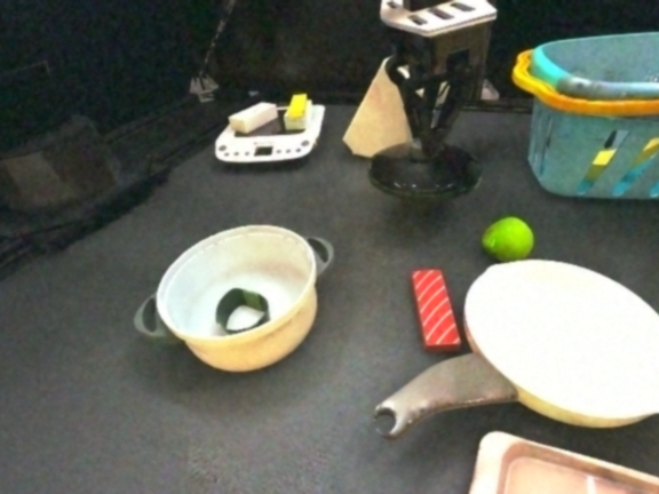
**Depth-wise, the red flat block at (x=435, y=332) or the toy pot at (x=279, y=267): which comes first?**
red flat block

**depth of the surface at (x=21, y=105)
I need it in millimeters. Number only.**
391

**How far is the pan at (x=550, y=350) from me, looking through this camera (millimeters)? Number only.**
237

**How far would I have to move to get from the pan at (x=550, y=350) to the toy pot at (x=279, y=267) in a straight line (millimeters)? Number only.**
226

**Distance from the red flat block at (x=435, y=332) to the teal bin at (x=578, y=105) (millimeters)? Number only.**
221

**Is the separation between the green toy fruit at (x=505, y=241) and the camera under 200 millimeters? Yes or no?**
No

**How much is the distance from the green toy fruit at (x=505, y=241) to the surface at (x=122, y=480) (millimeters)? Number only.**
320

